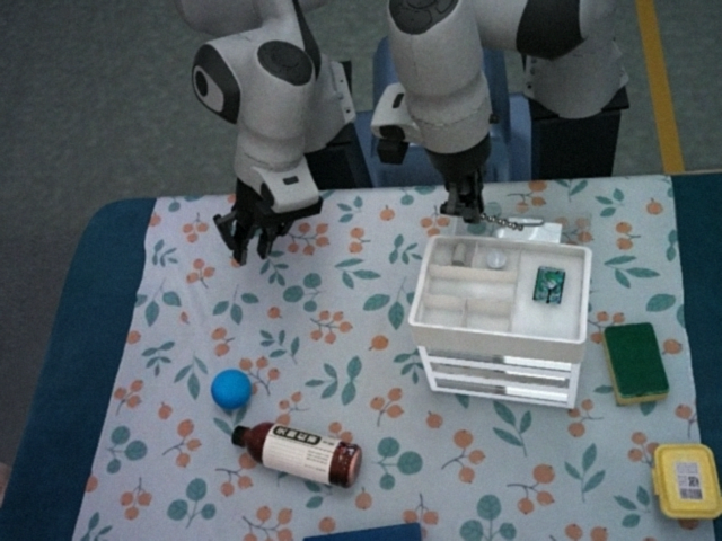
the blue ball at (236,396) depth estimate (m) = 1.188
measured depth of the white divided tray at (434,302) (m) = 1.022
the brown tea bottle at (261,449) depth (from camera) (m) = 1.129
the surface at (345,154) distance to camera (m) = 1.462
